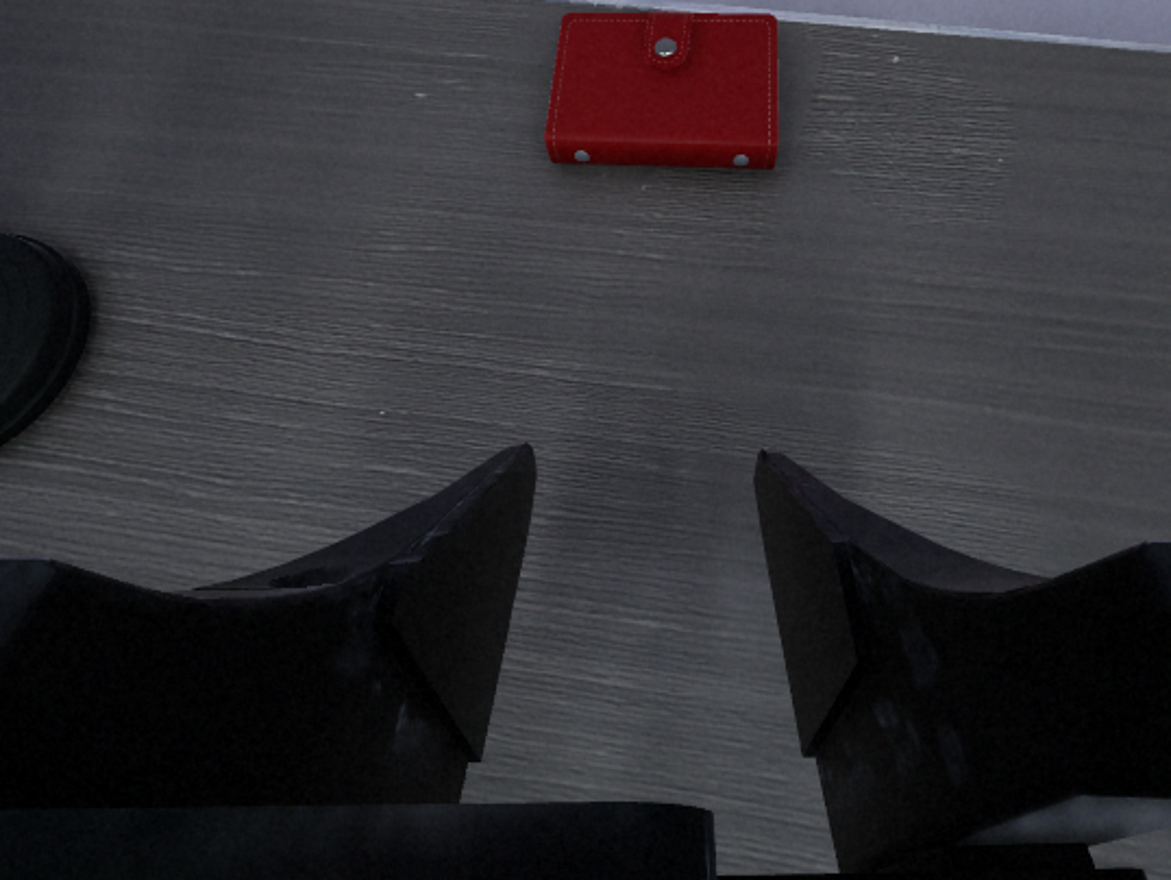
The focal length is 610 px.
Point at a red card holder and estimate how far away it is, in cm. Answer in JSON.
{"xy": [691, 70], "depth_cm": 28.3}
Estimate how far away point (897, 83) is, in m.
0.301
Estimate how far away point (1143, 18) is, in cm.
32.5
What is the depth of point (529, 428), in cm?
25.0
